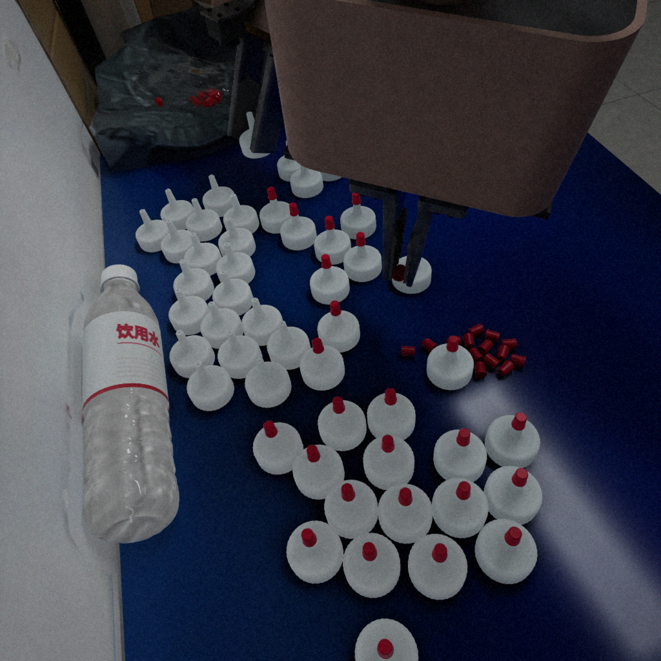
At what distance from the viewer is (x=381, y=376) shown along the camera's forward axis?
1.281ft

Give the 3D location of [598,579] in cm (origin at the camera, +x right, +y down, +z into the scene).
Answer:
(15.0, 14.0, 29.3)

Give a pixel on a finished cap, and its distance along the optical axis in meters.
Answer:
(336, 285), 0.432 meters

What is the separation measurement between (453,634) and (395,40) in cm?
29.4

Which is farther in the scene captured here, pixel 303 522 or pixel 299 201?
pixel 299 201

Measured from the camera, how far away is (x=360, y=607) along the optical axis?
0.297 m

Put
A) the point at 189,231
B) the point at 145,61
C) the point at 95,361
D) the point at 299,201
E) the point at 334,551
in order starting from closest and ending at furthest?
the point at 334,551 < the point at 95,361 < the point at 189,231 < the point at 299,201 < the point at 145,61

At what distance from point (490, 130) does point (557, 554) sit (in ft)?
0.781

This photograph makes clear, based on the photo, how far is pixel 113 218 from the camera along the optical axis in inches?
21.44

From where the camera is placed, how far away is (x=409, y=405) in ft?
1.171

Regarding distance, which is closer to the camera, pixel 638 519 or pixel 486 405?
pixel 638 519

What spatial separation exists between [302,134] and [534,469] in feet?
0.814

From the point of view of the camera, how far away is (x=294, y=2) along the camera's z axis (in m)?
0.209

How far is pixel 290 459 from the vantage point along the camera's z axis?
0.343 meters

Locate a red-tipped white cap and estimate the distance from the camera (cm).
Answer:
(330, 366), 38.2 cm

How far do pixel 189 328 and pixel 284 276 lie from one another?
0.313ft

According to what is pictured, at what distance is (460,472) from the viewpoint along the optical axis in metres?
0.324

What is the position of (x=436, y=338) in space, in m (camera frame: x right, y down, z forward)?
(0.082, 0.006, 0.406)

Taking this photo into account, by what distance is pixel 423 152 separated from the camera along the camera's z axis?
0.250m

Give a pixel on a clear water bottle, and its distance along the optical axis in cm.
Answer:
(132, 483), 30.1 cm
